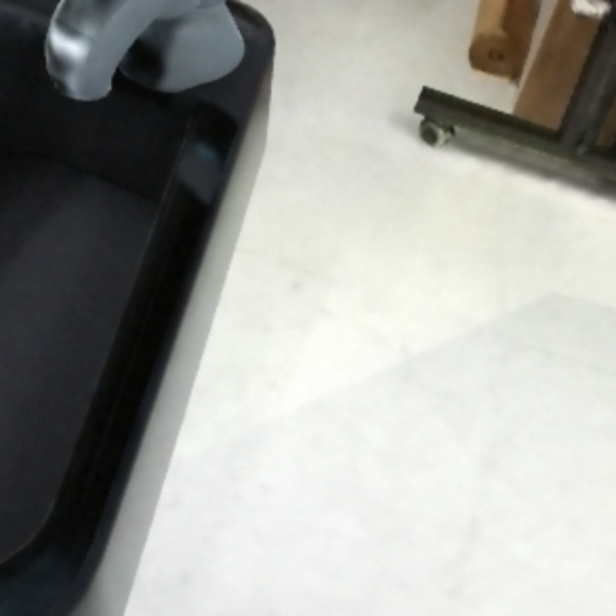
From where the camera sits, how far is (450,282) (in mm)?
1074

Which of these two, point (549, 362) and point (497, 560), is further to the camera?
point (549, 362)

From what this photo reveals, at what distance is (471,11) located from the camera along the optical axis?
1484 mm

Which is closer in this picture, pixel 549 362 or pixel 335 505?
pixel 335 505

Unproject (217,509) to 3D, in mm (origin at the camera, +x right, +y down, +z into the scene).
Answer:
(-87, 198, 861)

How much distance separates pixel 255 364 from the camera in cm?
96.9

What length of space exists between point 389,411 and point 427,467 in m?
0.077

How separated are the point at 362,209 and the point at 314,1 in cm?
51.2

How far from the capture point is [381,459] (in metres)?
0.911

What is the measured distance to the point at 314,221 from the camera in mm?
1115

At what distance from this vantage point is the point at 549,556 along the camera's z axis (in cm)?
86.1

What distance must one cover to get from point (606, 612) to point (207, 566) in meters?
0.391

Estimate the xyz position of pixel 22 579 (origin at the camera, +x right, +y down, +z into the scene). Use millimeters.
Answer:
(-41, 39, 129)

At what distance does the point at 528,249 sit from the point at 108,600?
3.412 feet

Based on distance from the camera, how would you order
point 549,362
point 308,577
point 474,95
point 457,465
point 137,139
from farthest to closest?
point 474,95, point 549,362, point 457,465, point 308,577, point 137,139

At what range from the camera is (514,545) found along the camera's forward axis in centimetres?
86.5

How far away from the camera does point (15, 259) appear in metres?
0.222

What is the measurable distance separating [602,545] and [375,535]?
0.239m

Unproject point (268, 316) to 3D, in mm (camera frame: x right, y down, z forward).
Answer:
(-46, 9, 1012)

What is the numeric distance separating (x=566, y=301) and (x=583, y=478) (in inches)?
9.88

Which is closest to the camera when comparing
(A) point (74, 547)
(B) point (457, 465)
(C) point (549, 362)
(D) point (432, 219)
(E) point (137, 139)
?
(A) point (74, 547)

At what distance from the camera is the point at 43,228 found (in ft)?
0.754

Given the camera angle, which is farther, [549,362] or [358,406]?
[549,362]
